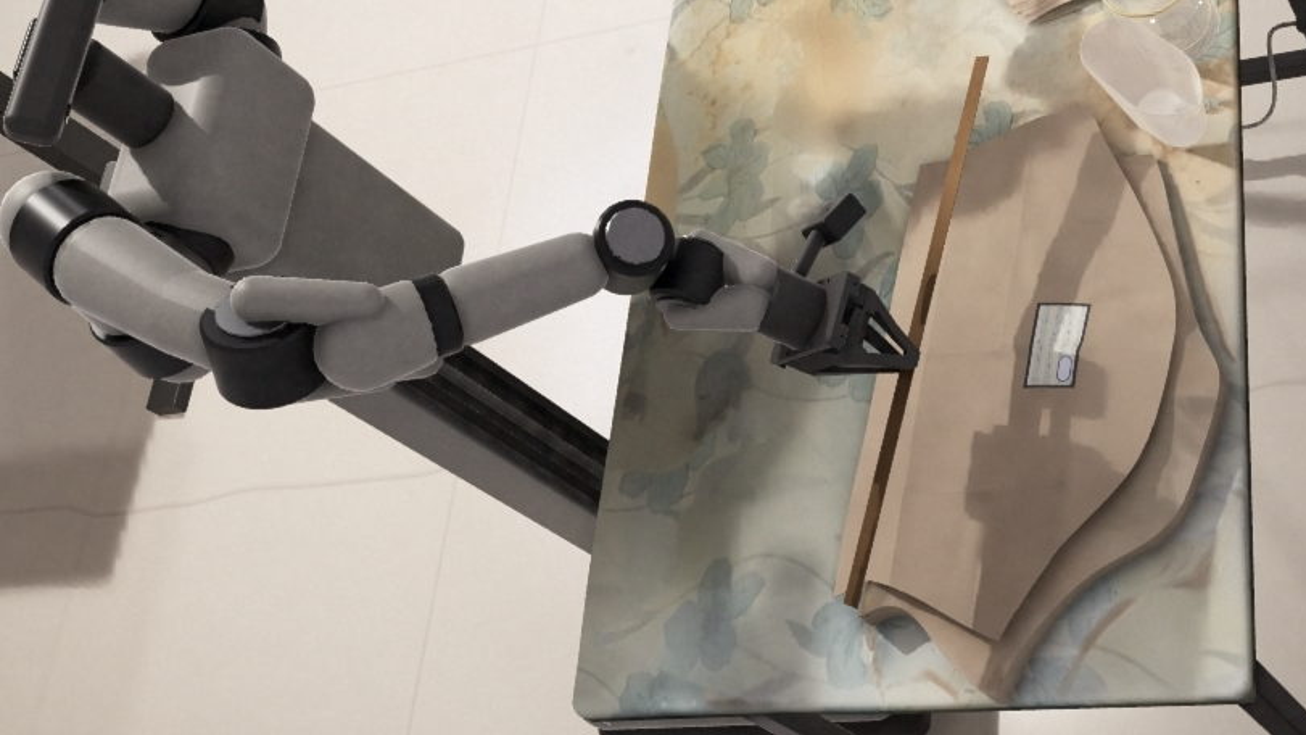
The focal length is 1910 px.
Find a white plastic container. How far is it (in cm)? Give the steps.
Location: (1123, 42)
Edges: (1095, 23), (1204, 132)
Size in the image = sqrt((1204 - 1095)**2 + (132 - 23)**2) = 154 px
Actual size ~ 13.9 cm
Distance = focal length * actual size / size in the image = 1910 * 13.9 / 154 = 172.4 cm
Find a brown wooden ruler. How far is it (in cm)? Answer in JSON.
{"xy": [926, 297], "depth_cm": 161.4}
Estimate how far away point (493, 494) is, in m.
2.342
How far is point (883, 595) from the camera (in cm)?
160.6
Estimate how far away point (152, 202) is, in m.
1.633
